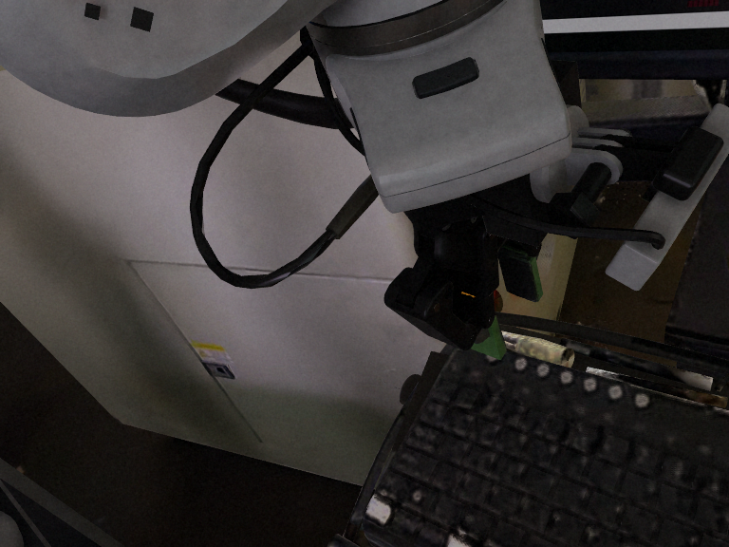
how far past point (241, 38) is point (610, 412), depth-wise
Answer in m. 0.217 m.
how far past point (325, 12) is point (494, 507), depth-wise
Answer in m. 0.155 m.
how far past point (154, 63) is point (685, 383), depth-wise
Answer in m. 0.237 m.
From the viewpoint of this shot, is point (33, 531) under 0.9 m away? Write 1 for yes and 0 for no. 1
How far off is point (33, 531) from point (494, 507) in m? 0.299 m.
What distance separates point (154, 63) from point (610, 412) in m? 0.338 m.
